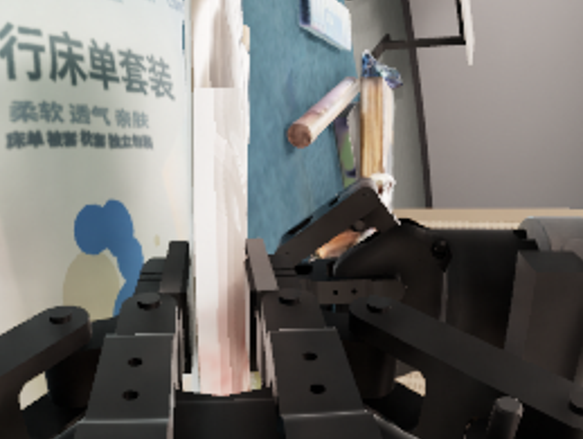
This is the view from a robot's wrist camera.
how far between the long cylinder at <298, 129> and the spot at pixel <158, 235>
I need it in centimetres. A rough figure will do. approx 27 cm
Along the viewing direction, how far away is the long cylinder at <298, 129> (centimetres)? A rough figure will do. 50 cm from the camera.
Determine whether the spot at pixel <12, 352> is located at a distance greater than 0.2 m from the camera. no
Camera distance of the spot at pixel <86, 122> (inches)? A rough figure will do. Depth: 8 in.
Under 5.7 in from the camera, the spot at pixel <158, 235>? no
